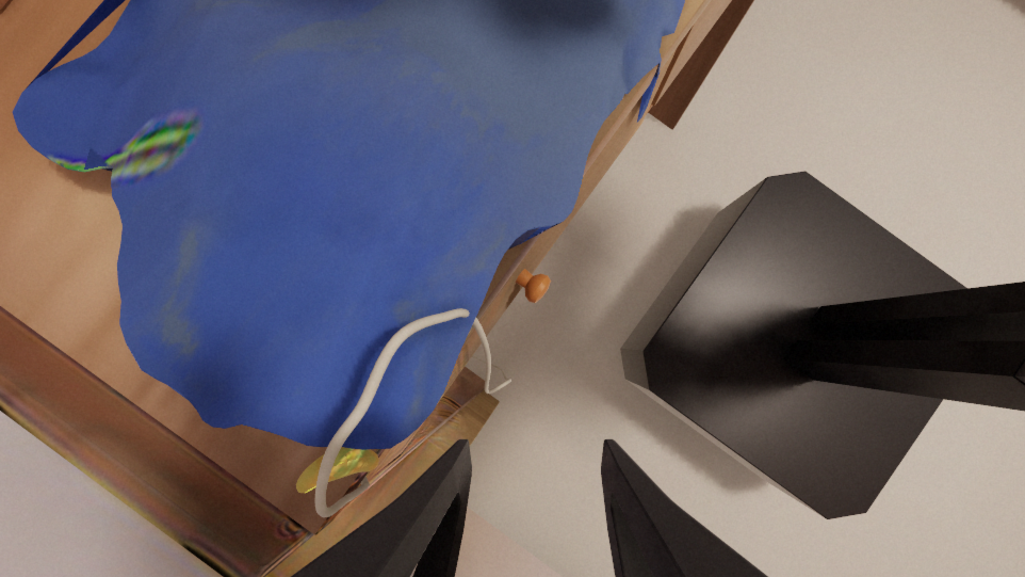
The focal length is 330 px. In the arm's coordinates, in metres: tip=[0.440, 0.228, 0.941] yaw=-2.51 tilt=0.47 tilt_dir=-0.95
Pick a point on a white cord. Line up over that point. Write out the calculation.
White cord: pixel (343, 463)
Going straight down, the gripper lands at: (540, 352)
Error right in the image ≈ -0.098 m
Error up in the image ≈ -0.026 m
Image right, in the arm's axes = (cos(yaw), sin(yaw)) = (cos(-2.51), sin(-2.51)) = (-0.807, -0.590)
Image up, in the arm's axes = (-sin(yaw), cos(yaw)) = (0.590, -0.807)
Move = error right × image right + error up × image up = -0.098 × (-0.807, -0.590) + (-0.026) × (0.590, -0.807) = (0.064, 0.079) m
Goal = tip + move = (0.440, 0.228) + (0.064, 0.079) = (0.504, 0.307) m
Length of the move = √(0.064² + 0.079²) = 0.102 m
Lined up before the move (within 0.02 m)? 0.102 ≥ 0.02, so no
